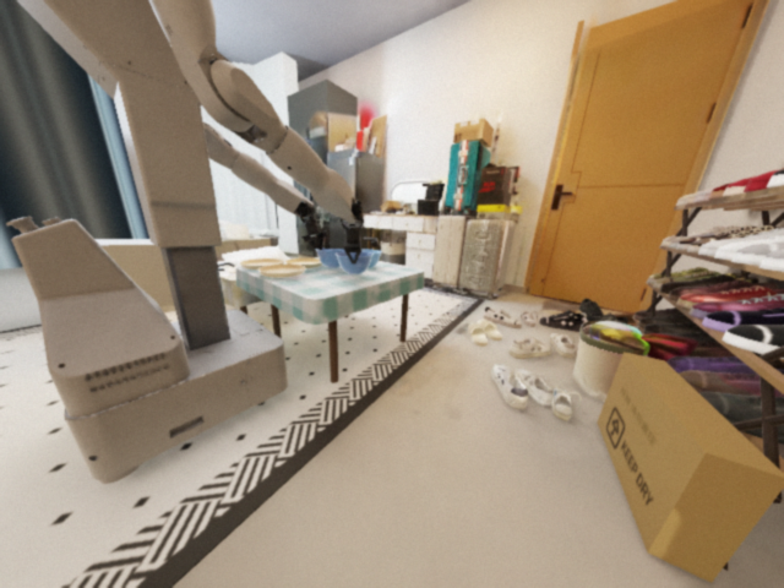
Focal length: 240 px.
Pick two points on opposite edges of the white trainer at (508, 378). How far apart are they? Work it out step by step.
True span ≈ 23.0 cm
Endpoints: (499, 363), (525, 407)
Span in pixels = √((525 − 499)² + (407 − 363)²) = 51 px
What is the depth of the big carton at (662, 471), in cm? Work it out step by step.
True span ≈ 32.2 cm
Endpoints: (629, 507), (719, 412)
Span in pixels = √((719 − 629)² + (507 − 412)²) = 131 px
Distance = focal length × true span / span in pixels = 240 × 32.2 / 131 = 59.0 cm
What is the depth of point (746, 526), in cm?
45.2
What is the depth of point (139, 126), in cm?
59.4
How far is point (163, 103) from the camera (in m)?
0.616
